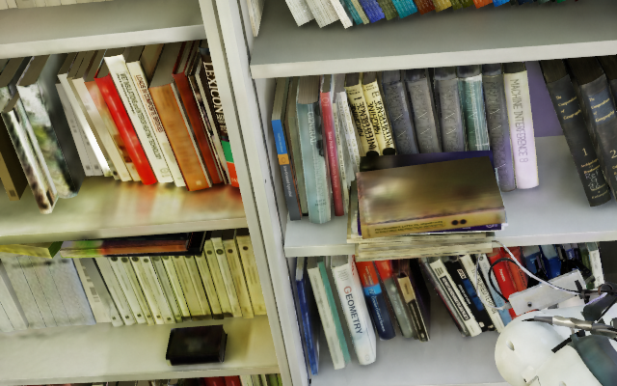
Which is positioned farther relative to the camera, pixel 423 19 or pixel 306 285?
pixel 306 285

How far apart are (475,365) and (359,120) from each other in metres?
0.613

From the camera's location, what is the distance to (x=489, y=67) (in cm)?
164.8

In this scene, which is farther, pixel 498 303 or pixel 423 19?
pixel 498 303

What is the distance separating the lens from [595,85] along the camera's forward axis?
5.015 feet

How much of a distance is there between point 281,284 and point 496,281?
48.4cm

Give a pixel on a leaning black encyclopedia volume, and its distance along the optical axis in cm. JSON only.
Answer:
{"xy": [564, 111], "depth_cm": 157.9}

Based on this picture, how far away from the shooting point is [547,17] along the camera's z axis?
4.909ft

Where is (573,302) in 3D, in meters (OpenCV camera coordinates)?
(0.440, 0.182, 1.546)

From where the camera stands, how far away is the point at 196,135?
1.717 m

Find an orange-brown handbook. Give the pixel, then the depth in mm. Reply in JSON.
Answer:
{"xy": [159, 83], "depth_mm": 1643}

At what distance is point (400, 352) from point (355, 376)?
0.115 metres

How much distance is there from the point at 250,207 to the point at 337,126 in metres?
0.213

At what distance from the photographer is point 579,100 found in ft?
5.467

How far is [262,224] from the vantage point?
1.636 metres

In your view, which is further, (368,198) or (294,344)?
(294,344)

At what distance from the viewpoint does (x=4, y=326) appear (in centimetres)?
209.1

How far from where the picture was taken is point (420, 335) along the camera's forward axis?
200.1 centimetres

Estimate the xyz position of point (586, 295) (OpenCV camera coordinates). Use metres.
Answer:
(0.458, 0.169, 1.532)

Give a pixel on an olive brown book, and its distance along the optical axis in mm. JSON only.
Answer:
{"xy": [401, 195], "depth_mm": 1576}
